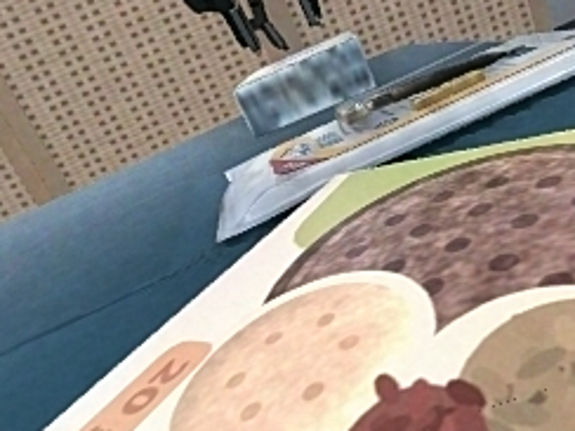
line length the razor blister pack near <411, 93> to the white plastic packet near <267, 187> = 11 centimeters.
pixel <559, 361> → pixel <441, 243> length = 3 centimeters.
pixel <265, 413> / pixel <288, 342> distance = 1 centimeter.
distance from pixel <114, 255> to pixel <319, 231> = 26 centimeters.
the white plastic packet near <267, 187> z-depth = 28 centimeters.
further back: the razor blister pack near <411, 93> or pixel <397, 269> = The razor blister pack near <411, 93>.
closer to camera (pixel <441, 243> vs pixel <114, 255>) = Pixel <441, 243>.
